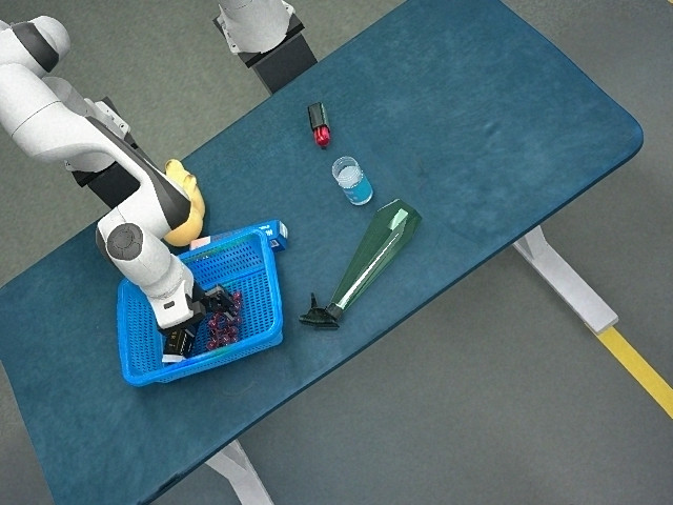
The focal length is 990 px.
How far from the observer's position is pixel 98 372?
212.4cm

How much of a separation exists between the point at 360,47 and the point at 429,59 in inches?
7.33

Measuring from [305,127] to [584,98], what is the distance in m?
0.62

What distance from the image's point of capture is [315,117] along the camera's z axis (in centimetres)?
221.5

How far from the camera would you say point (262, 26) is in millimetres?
2365

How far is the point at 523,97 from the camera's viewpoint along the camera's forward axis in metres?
2.08

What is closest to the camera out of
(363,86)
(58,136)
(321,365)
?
(58,136)

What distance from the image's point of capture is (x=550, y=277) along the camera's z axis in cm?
263.7

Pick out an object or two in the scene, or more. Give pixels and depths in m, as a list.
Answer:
- green spray bottle (393,234): 1.953 m
- dark block (321,138): 2.185 m
- blue basket (263,240): 2.009 m
- clear plastic jar (347,169): 2.074 m

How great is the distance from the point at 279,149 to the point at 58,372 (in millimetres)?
692

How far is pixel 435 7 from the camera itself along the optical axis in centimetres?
230.1

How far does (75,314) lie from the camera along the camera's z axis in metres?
2.23

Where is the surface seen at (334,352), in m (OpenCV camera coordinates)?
(-0.003, 0.196, 1.940)

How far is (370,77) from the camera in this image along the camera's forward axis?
2.27 m

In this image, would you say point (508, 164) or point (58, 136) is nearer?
point (58, 136)

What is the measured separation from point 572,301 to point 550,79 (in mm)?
718

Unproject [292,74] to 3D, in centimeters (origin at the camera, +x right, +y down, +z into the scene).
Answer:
(-11.0, -44.7, 249.5)

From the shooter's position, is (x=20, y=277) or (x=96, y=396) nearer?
(x=96, y=396)
